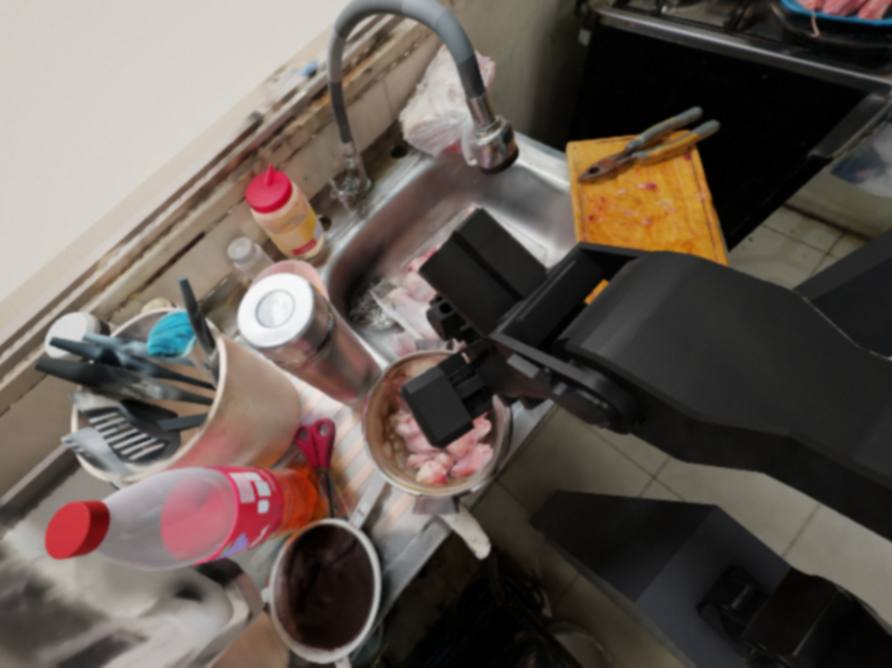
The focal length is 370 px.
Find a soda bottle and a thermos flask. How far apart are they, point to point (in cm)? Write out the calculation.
Soda bottle: pixel (194, 522), depth ≈ 27.7 cm
Thermos flask: pixel (349, 368), depth ≈ 40.0 cm
Offset in the image plane ≈ 14.4 cm
Depth offset = 40.0 - 27.7 = 12.3 cm
Total distance = sqrt(offset in the image plane^2 + depth offset^2) = sqrt(14.4^2 + 12.3^2) = 18.9 cm
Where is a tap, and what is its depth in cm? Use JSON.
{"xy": [495, 144], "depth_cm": 37.9}
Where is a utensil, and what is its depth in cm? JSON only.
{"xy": [161, 390], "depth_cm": 42.6}
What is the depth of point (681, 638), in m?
0.370
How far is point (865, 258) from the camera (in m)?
0.608
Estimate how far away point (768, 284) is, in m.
0.132
